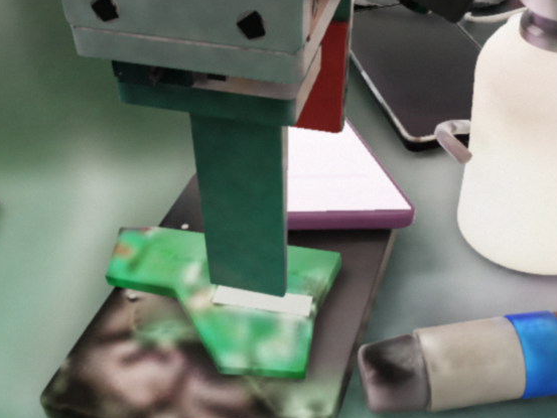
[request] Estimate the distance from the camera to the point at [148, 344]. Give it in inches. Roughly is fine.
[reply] 11 inches.
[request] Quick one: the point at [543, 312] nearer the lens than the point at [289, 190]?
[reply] Yes.
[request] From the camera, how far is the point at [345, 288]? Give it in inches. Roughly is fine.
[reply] 11 inches.
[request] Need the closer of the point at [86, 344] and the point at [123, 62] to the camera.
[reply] The point at [123, 62].
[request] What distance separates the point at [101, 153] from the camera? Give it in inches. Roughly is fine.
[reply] 16 inches.
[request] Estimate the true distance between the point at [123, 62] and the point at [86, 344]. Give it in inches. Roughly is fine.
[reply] 7 inches.
